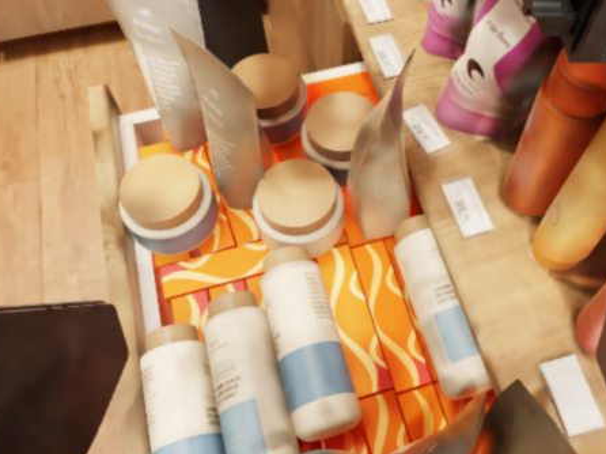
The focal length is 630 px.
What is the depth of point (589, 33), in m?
0.218
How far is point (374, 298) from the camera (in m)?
0.620
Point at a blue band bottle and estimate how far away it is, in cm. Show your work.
Pixel: (197, 427)
Edges: (151, 448), (222, 434)
Apparent size = sqrt((222 - 151)**2 + (448 - 434)**2) = 72 px
True size ~ 5.6 cm
Distance from the camera = focal length * true size / apparent size = 630 * 5.6 / 72 = 49.0 cm
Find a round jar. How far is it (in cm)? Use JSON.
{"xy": [328, 234], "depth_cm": 60.7}
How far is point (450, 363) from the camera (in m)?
0.538
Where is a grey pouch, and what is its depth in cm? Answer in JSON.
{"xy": [223, 121], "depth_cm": 54.3}
